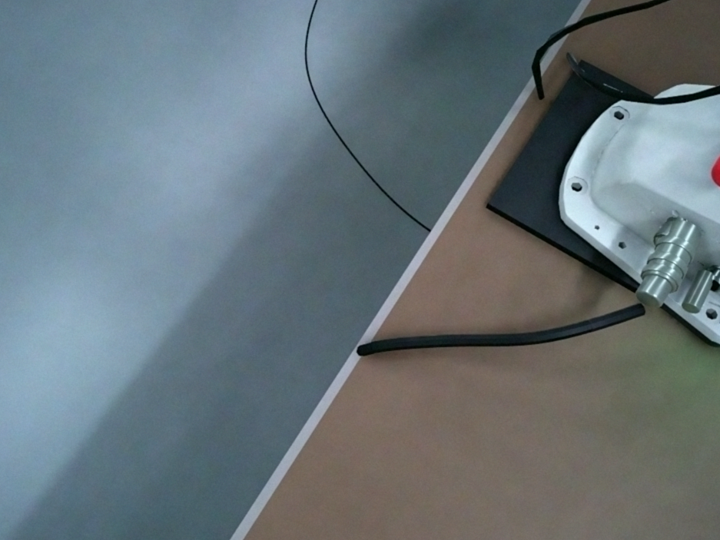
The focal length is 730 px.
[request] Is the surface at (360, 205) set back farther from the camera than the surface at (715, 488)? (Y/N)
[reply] Y.
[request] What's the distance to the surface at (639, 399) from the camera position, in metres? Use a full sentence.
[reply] From the lens, the surface at (639, 399) is about 0.51 m away.
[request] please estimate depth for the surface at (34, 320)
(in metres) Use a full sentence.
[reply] From the viewpoint of this photo, the surface at (34, 320) is 1.25 m away.
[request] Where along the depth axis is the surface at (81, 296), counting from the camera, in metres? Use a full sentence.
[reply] Seen from the camera, the surface at (81, 296) lies at a depth of 1.27 m.
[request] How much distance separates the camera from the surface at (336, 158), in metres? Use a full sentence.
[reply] Along the camera's viewing axis, the surface at (336, 158) is 1.42 m out.
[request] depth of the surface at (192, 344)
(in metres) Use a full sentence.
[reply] The surface at (192, 344) is at a depth of 1.25 m.
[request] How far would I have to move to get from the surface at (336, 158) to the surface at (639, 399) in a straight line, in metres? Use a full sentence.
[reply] The surface at (336, 158) and the surface at (639, 399) sit about 0.98 m from each other.
